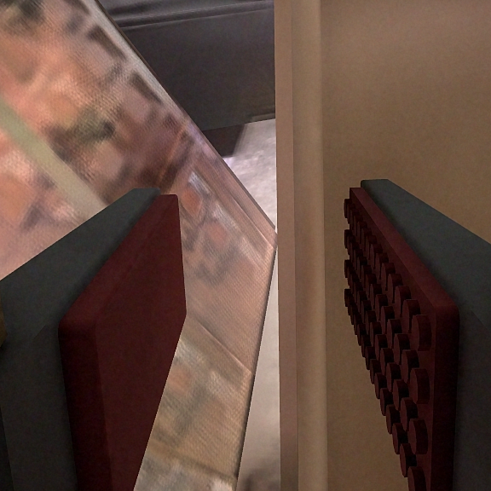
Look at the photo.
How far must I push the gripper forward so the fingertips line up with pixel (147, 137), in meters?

That'd be 0.174 m.

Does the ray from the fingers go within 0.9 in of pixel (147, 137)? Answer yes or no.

No

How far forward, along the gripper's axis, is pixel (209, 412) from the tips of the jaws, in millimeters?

Around 126 mm forward.

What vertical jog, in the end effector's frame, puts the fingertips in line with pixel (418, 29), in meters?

Move the gripper 0.038 m up.

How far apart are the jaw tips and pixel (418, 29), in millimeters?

About 76 mm straight-line.

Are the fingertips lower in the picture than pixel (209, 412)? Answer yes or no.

No.

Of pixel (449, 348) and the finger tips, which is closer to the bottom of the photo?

Pixel (449, 348) is nearer the bottom of the photo than the finger tips.

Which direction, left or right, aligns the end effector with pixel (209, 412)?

My answer: left.

